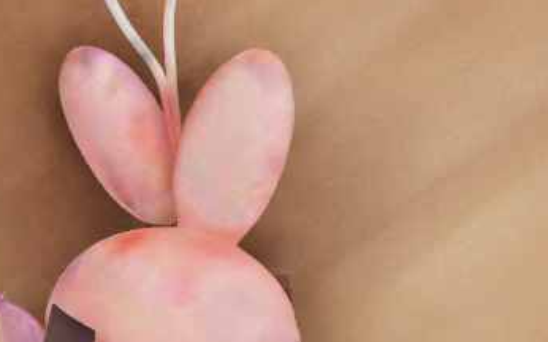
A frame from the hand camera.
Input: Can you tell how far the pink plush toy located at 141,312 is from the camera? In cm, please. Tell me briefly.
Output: The z-distance from the camera to the pink plush toy located at 141,312 is 15.5 centimeters.
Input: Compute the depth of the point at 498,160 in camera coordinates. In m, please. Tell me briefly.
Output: The point at 498,160 appears at a camera distance of 0.182 meters.
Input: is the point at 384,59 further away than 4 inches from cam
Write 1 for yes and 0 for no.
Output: 1
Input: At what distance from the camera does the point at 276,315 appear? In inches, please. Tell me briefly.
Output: The range from the camera to the point at 276,315 is 6.1 inches.
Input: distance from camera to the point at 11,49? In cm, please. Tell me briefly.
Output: The point at 11,49 sits 17.2 centimeters from the camera.
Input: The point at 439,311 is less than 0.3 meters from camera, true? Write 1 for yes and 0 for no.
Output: 1
